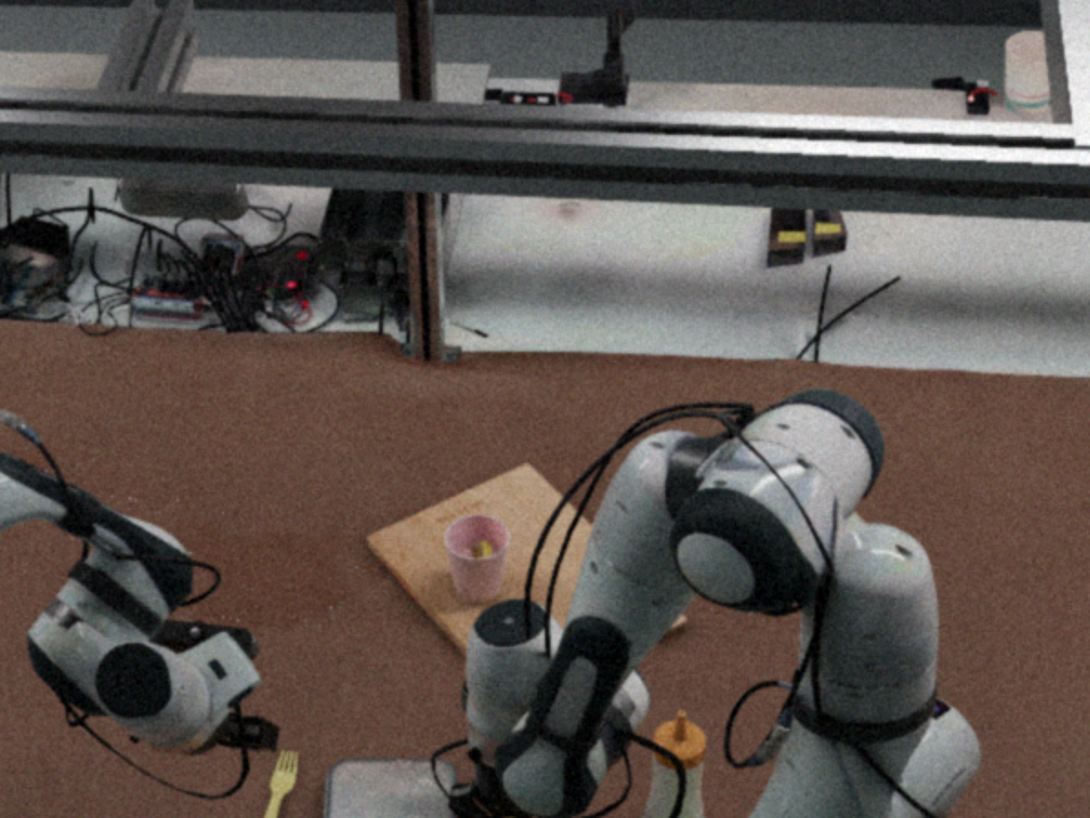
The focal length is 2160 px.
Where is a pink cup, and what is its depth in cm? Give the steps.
Location: (467, 572)
Opposite edges: (477, 515), (477, 601)
Size in pixels = 601 - 515 = 86 px
Real size ≈ 10.2 cm
Depth = focal length · real size / size in pixels = 2160 · 10.2 / 86 = 256.2 cm
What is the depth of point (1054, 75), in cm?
130.6
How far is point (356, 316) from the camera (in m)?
3.045
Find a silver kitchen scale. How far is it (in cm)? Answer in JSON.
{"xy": [374, 813], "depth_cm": 234.9}
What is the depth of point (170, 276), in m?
3.048
